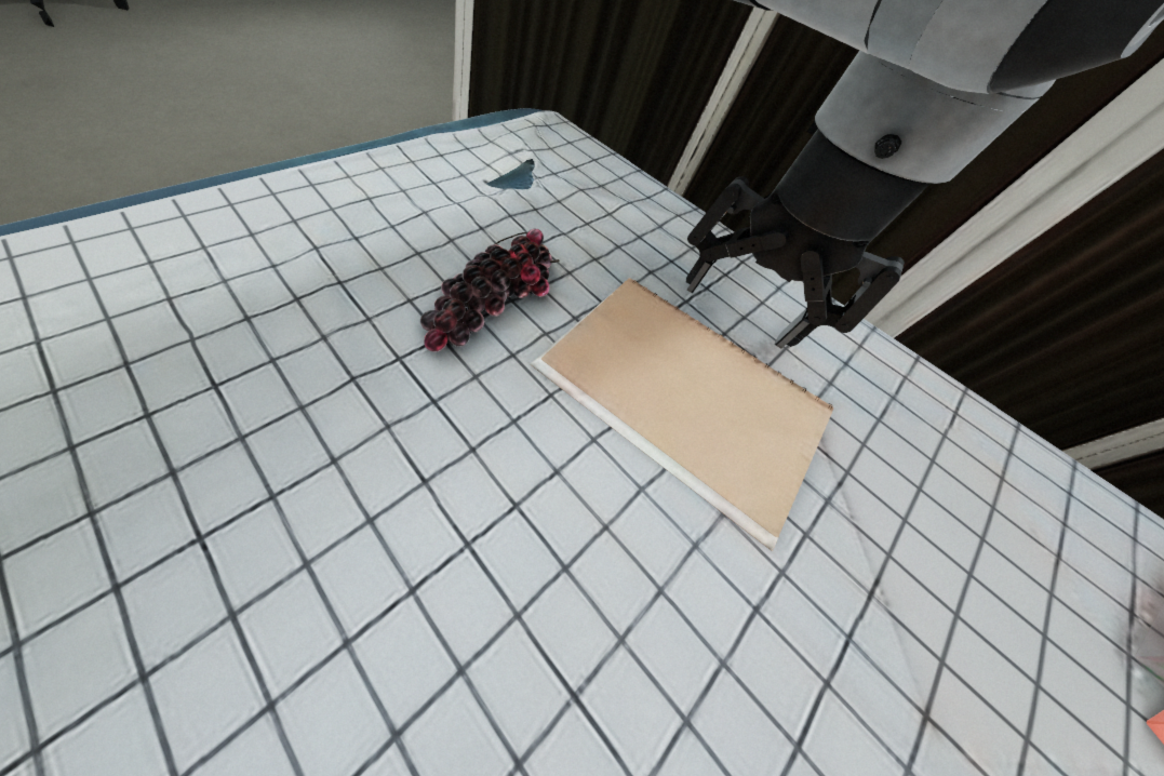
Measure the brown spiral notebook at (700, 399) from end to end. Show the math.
True size: about 20.7 cm
Opposite edges: (588, 313), (802, 478)
Size in pixels = sqrt((802 - 588)^2 + (478 - 313)^2) = 270 px
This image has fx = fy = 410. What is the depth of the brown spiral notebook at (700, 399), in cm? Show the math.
Depth = focal length * true size / size in pixels = 410 * 20.7 / 270 = 31.4 cm
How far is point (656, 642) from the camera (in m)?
0.236
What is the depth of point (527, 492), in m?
0.274
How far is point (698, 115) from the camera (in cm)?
82.9
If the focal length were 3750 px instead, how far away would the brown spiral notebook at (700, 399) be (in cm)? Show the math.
Depth = focal length * true size / size in pixels = 3750 * 20.7 / 270 = 287.5 cm
